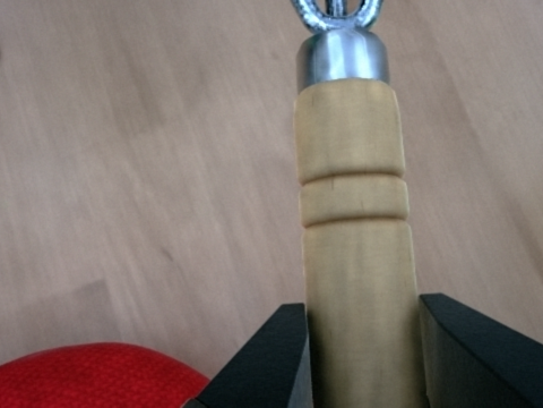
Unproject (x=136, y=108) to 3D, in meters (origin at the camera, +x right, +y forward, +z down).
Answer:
(-0.049, 0.261, -0.035)

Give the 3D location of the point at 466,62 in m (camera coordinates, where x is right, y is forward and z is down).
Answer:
(0.072, 0.261, -0.052)

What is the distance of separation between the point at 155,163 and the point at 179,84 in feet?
0.102

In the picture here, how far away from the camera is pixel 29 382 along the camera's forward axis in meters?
0.187

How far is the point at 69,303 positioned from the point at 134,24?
0.105 metres

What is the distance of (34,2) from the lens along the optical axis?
10.74 inches

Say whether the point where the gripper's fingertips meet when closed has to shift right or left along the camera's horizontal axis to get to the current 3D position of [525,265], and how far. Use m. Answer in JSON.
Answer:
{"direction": "right", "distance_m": 0.073}

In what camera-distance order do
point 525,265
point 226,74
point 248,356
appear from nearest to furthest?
point 248,356, point 525,265, point 226,74

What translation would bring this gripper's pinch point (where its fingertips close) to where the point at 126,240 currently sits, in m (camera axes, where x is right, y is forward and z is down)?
(-0.064, 0.141, -0.007)

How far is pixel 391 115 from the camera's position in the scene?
4.17 inches

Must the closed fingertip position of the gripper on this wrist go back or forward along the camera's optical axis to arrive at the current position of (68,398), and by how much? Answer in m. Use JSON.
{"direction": "forward", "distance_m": 0.074}

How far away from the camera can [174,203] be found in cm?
25.3

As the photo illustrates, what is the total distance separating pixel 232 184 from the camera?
25.3 cm

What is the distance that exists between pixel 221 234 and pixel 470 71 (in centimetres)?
10.8

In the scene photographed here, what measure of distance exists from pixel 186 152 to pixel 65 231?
1.98 inches

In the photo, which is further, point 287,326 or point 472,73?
point 472,73

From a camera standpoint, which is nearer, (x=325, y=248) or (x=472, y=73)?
(x=325, y=248)

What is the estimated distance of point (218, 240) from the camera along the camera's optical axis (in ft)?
0.816

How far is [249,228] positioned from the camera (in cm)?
24.9

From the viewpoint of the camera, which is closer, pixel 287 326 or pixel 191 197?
pixel 287 326

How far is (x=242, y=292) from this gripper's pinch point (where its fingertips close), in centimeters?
13.8

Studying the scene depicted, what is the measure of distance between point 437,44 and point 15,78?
0.156 meters

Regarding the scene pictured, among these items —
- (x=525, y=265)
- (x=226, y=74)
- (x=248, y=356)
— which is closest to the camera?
(x=248, y=356)

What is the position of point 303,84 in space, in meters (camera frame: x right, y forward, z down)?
(0.005, 0.109, -0.018)

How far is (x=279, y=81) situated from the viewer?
0.262 m

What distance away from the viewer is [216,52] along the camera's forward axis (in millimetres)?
265

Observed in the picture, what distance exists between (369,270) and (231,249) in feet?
0.497
